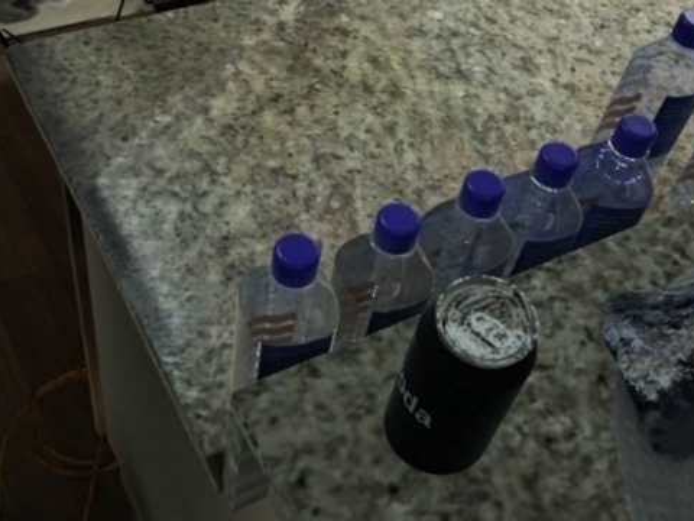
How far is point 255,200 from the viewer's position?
0.833 metres

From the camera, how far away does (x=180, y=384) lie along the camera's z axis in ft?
2.338

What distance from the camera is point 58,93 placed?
2.876ft

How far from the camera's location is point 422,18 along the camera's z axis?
1.023 m

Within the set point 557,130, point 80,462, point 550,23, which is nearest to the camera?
point 557,130

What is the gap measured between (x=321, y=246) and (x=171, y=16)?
1.051 feet

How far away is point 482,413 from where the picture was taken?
494 millimetres

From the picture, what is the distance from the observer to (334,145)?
887 mm

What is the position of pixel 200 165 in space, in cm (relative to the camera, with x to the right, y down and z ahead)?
(-13.1, -8.4, 84.8)

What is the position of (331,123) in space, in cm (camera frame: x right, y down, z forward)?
(-1.4, -13.0, 90.4)

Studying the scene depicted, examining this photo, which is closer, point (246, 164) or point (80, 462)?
point (246, 164)

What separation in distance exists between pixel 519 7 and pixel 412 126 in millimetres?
246

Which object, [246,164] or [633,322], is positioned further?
[246,164]

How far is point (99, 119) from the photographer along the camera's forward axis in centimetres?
86.4

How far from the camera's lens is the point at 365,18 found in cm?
100.9

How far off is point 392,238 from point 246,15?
18.57 inches

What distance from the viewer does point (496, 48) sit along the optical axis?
3.314 feet

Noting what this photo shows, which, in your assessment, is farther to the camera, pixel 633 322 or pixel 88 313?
pixel 88 313

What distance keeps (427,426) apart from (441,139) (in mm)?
451

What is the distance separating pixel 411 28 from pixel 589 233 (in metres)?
0.371

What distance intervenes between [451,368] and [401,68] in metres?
0.551

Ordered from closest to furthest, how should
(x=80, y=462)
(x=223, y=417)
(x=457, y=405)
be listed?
(x=457, y=405)
(x=223, y=417)
(x=80, y=462)

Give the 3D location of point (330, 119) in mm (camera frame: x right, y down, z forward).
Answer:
(-16, -135, 908)
